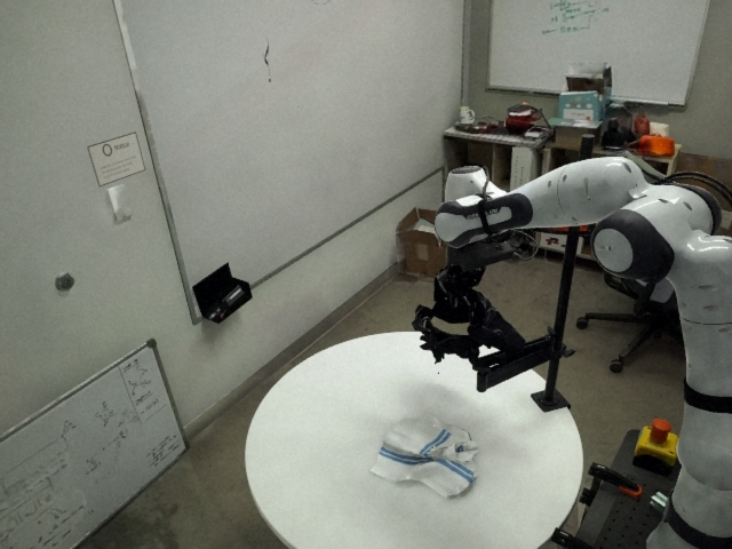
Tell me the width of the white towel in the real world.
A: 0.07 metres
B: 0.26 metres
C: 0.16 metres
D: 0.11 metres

B

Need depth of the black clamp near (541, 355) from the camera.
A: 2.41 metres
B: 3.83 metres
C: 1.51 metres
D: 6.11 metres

C

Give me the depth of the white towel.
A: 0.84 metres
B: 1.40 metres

B

